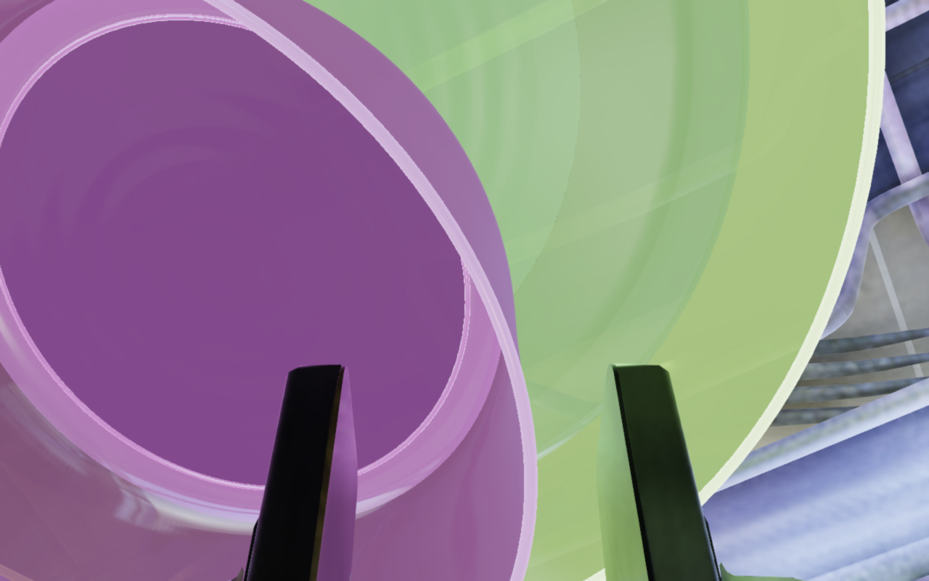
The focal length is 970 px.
Range to the point at 858,367? 9 inches.
State the lateral offset of the point at 813,447 with respect to the gripper tips. Right by 2 inches.
Relative to the gripper, how far over to the left or right is the point at 858,367? Right by 3 inches.
Check whether the point at 730,526 sits less than 1.4 inches away from the jaw tips. Yes or no? No.
